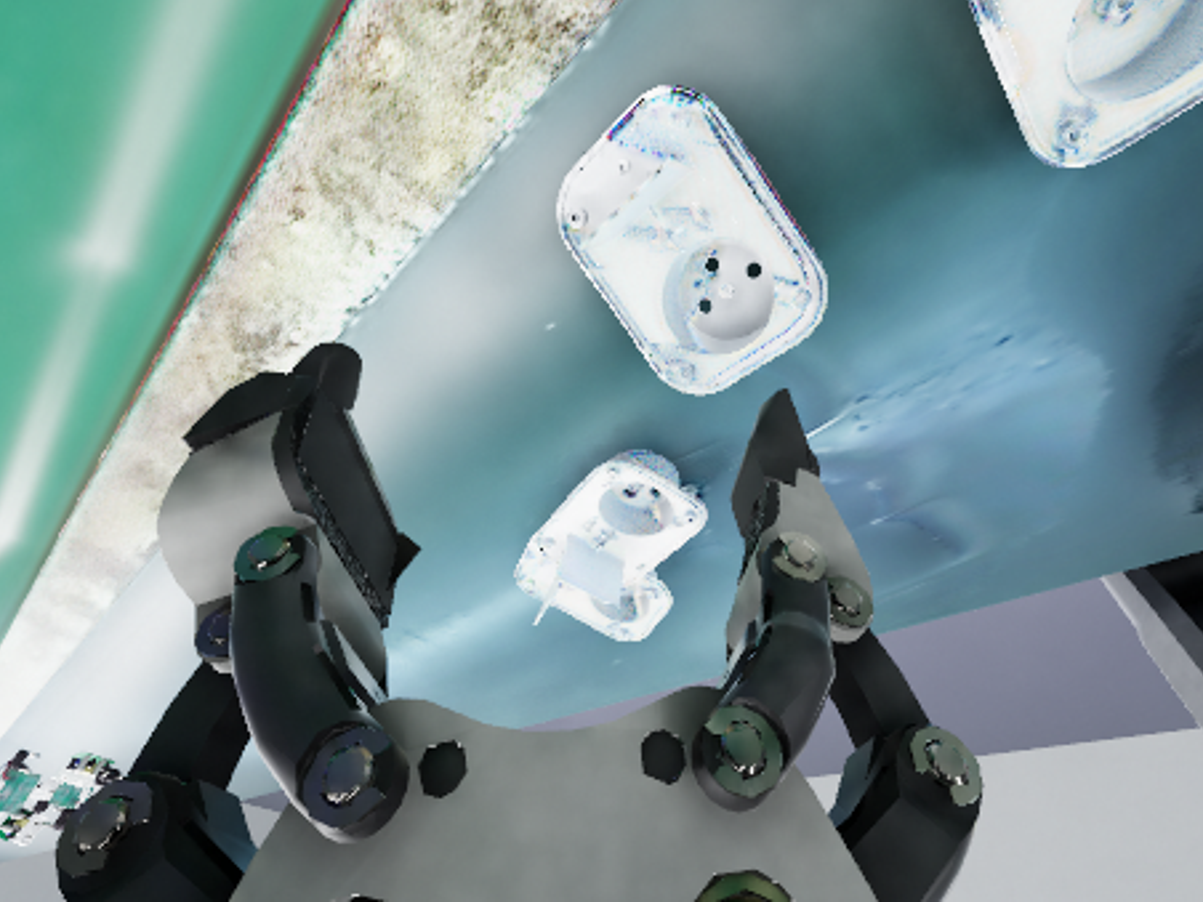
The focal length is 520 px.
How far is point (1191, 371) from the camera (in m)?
0.184
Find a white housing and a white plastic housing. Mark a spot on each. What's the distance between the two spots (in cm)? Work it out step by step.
White housing: pixel (648, 227), depth ≈ 15.4 cm
White plastic housing: pixel (616, 530), depth ≈ 24.0 cm
Gap in the image plane ≈ 10.9 cm
Depth gap = 24.0 - 15.4 = 8.6 cm
Distance = sqrt(gap in the image plane^2 + depth gap^2) = sqrt(10.9^2 + 8.6^2) = 13.9 cm
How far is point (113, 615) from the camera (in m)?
0.411
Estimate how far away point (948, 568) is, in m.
0.274
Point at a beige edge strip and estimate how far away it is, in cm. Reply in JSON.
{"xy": [379, 139], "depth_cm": 15.4}
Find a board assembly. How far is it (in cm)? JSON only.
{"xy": [14, 786], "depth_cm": 73.8}
